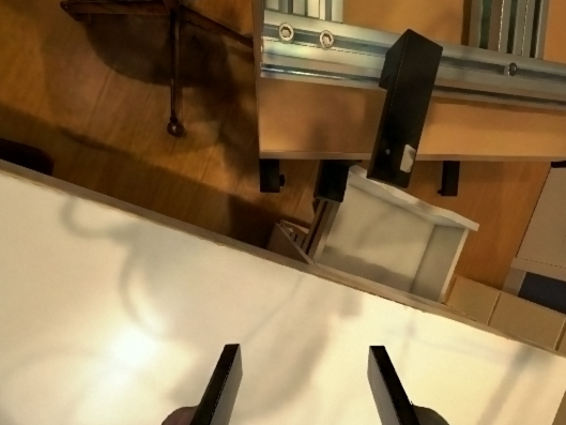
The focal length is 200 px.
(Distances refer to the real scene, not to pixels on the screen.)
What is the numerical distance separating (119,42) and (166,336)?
107.8 cm

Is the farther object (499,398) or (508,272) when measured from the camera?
(508,272)

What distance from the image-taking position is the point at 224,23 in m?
0.856

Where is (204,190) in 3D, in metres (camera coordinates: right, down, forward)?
(-0.306, -0.090, 0.882)

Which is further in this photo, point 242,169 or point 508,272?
point 508,272

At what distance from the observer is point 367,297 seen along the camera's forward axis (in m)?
0.195

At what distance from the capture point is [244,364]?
183 mm

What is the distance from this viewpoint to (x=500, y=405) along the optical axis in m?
0.230

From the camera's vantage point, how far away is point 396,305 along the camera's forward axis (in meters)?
0.200

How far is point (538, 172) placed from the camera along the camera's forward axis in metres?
1.108

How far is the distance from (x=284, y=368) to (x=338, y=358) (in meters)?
0.057

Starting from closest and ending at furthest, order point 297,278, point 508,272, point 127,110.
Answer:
point 297,278
point 127,110
point 508,272

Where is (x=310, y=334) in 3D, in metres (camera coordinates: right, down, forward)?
(0.031, 0.120, 0.190)

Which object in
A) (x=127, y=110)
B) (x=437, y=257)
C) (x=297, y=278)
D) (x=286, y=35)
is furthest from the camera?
(x=127, y=110)

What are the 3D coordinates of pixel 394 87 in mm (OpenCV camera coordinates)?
(72, -78, 120)

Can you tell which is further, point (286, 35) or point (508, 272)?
point (508, 272)

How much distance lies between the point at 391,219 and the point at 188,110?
85.4 cm

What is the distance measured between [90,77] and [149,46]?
23.4 centimetres

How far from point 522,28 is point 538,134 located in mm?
121

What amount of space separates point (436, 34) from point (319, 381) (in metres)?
0.354

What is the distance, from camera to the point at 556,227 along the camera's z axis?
989 millimetres

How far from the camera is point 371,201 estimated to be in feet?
1.466

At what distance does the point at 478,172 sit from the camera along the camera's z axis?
105.0 cm
